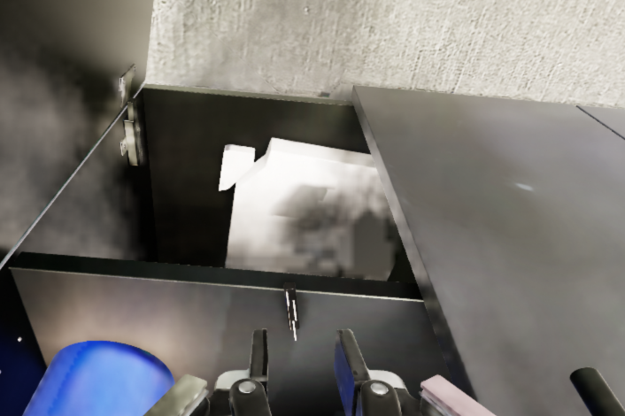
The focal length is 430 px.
The sideways and vertical offset from the gripper's axis to the spot at pixel (591, 160) is 0.33m right and 0.04m up.
Moving straight along its axis, the tool tip reaches the level of the spot at pixel (442, 312) after 0.07m.
The side offset from the fingertips to the spot at pixel (442, 312) works out to 0.09m right.
Laterally, the spot at pixel (518, 321) lies away from the gripper tips by 0.14m right.
Looking down the gripper's axis, the fingertips are behind the spot at pixel (518, 321) by 0.07m.
